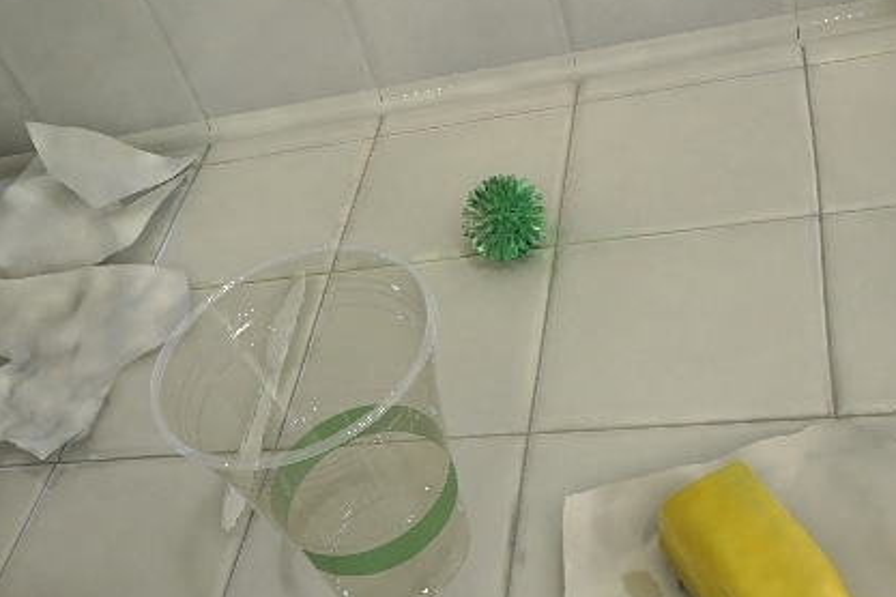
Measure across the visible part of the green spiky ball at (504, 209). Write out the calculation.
Actual span: about 3.8 cm
Opposite edges: (504, 176), (504, 261)
Apparent span = 261 - 176 = 85 px
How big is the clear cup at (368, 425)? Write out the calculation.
Actual span: about 11.7 cm
Opposite edges: (217, 288), (468, 515)
Apparent span = sqrt((468 - 217)^2 + (515 - 288)^2) = 338 px
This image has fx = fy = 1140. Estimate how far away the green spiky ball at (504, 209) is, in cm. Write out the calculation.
Depth = focal length * actual span / apparent span = 1140 * 3.8 / 85 = 51.0 cm
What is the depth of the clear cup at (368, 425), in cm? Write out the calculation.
Depth = focal length * actual span / apparent span = 1140 * 11.7 / 338 = 39.5 cm
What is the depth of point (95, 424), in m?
0.533
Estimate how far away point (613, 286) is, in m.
0.484
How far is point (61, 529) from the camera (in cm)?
49.0
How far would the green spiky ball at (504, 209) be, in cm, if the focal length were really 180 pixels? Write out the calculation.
Depth = focal length * actual span / apparent span = 180 * 3.8 / 85 = 8.0 cm
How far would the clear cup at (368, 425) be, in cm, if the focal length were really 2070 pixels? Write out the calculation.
Depth = focal length * actual span / apparent span = 2070 * 11.7 / 338 = 71.7 cm
